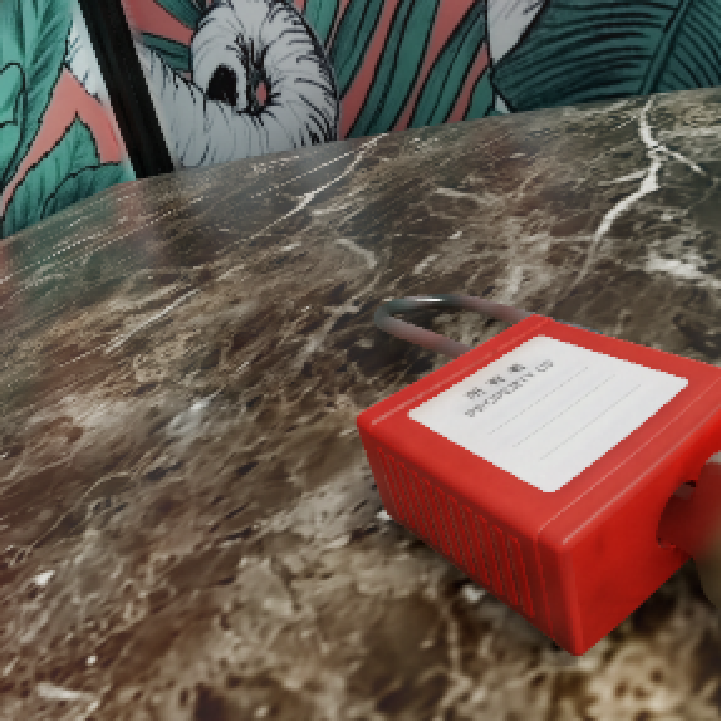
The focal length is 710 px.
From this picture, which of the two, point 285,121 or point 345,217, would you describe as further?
point 285,121

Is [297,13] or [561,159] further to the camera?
[297,13]

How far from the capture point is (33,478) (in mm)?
156

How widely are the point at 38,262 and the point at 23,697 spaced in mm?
336

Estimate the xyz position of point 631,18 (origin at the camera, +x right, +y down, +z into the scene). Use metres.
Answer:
(0.180, -0.215, 0.396)

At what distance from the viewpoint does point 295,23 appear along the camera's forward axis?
1.716 feet

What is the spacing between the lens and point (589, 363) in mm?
99

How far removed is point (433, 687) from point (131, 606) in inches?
2.11

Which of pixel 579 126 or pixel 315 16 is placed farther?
pixel 315 16

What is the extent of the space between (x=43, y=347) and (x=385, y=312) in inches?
5.62

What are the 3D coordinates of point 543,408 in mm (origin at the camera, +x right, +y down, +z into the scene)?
(25, 7, 93)

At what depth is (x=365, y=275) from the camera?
218mm

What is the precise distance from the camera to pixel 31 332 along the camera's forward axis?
260 millimetres

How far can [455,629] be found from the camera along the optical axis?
91 mm

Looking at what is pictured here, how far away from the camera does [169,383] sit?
185 mm

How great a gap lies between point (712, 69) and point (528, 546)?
0.428m

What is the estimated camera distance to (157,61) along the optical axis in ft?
2.027

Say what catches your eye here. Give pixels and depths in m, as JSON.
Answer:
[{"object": "red padlock", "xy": [513, 463], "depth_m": 0.084}]
